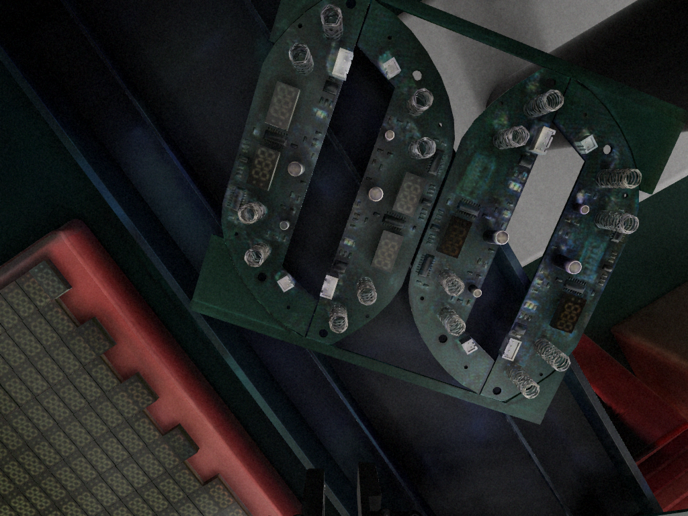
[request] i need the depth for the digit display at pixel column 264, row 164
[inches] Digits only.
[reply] 7.7
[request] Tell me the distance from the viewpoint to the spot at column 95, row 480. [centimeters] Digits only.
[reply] 24.1
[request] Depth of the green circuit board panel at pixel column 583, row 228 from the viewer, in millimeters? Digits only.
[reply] 208
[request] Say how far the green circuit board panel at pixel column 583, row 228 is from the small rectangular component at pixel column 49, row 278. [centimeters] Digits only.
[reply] 27.2
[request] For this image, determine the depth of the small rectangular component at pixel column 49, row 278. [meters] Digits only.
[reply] 0.222
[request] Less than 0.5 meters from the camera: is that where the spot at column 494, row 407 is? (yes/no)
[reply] yes
